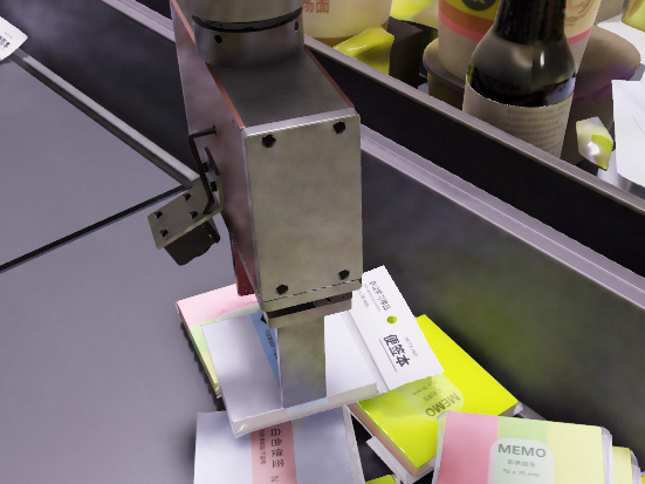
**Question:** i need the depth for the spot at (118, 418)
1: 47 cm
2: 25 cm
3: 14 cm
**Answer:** 1

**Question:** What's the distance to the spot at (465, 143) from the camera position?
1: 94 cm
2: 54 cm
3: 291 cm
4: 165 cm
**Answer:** 2

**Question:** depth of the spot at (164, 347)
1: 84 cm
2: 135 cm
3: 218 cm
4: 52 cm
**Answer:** 4

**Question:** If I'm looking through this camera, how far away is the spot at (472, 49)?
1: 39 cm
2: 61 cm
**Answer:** 2

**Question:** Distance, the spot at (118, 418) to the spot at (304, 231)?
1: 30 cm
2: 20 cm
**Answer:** 2

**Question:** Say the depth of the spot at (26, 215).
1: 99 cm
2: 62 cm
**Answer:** 2

